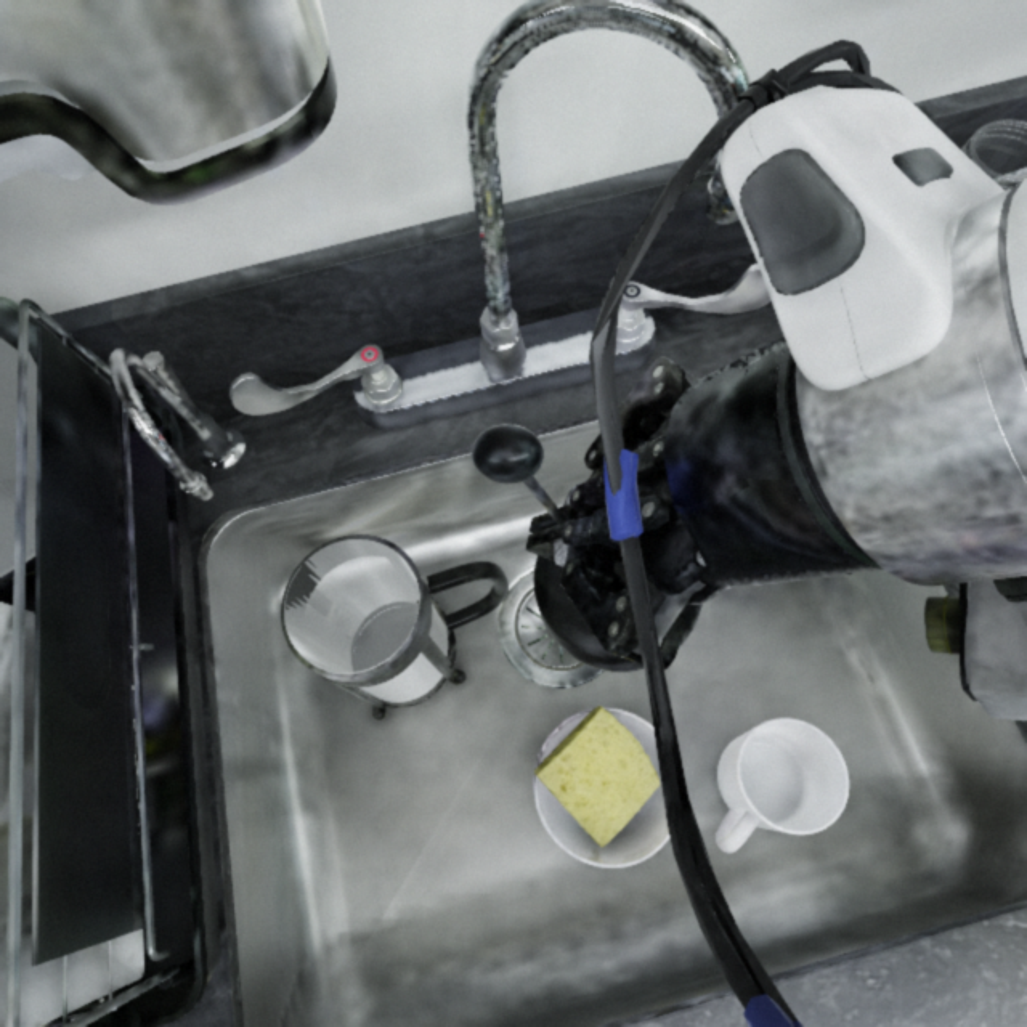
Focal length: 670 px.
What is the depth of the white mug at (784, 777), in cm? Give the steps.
Real span ≈ 10.3 cm
Opposite edges: (720, 793), (845, 763)
Span in pixels = sqrt((845 - 720)^2 + (793 - 763)^2) = 129 px
Distance = focal length * real span / span in pixels = 670 * 10.3 / 129 = 53.5 cm
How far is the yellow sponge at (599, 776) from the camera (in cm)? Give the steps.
Real span ≈ 7.8 cm
Opposite edges: (566, 810), (636, 739)
Span in pixels = sqrt((636 - 566)^2 + (810 - 739)^2) = 100 px
Distance = focal length * real span / span in pixels = 670 * 7.8 / 100 = 52.3 cm
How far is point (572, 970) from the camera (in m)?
0.52
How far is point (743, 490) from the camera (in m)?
0.19
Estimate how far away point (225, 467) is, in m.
0.54
